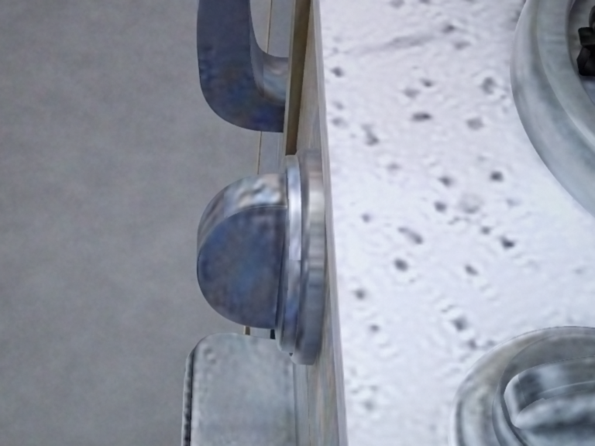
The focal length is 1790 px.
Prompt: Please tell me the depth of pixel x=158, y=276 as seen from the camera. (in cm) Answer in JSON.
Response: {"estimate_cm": 118.3}

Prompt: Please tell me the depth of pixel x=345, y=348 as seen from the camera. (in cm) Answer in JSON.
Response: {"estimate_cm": 35.7}

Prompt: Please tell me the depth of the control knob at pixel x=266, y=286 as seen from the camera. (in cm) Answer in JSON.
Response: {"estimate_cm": 45.7}

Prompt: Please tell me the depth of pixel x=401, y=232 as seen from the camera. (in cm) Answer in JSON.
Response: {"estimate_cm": 38.0}

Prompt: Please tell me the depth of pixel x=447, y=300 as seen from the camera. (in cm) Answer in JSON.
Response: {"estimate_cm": 36.8}

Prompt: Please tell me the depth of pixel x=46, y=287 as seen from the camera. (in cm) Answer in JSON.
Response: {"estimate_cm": 116.9}

